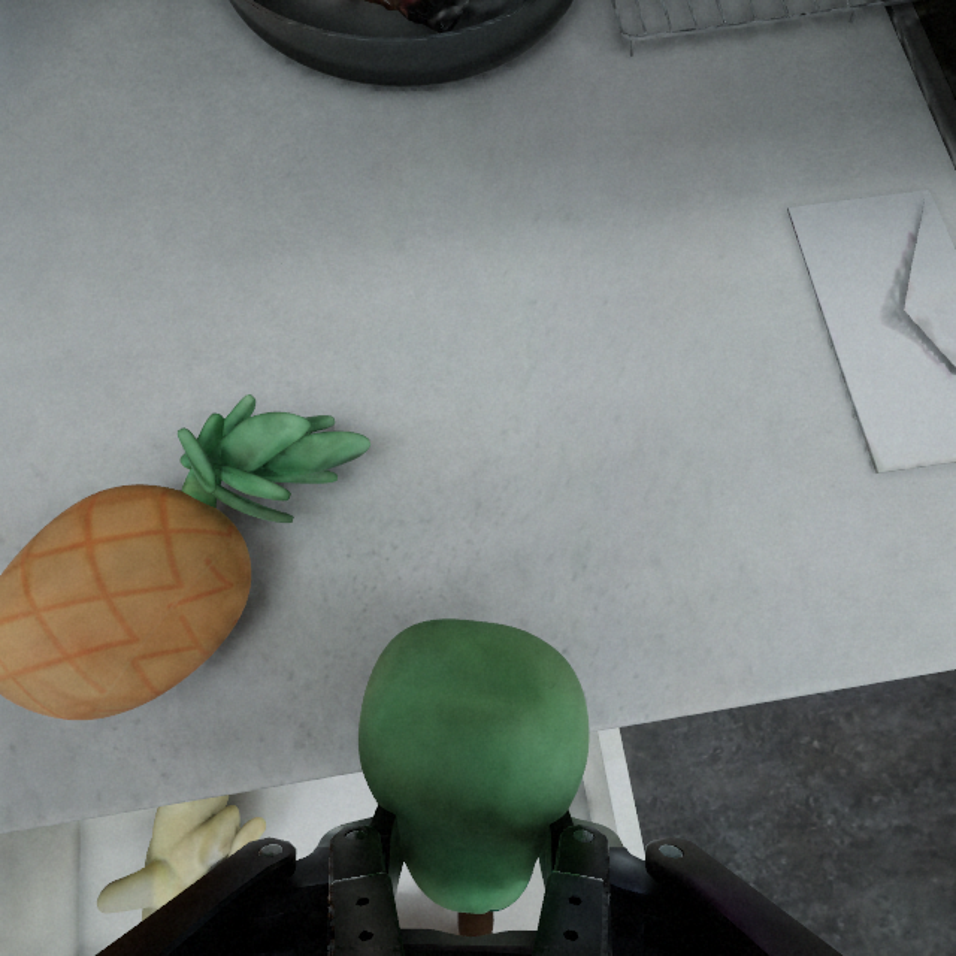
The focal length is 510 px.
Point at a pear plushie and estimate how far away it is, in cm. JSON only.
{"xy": [465, 750], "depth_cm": 12.3}
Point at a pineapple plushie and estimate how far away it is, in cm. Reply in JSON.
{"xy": [118, 643], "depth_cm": 17.7}
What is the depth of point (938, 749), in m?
1.05
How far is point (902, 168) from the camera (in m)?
0.32
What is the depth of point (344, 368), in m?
0.28
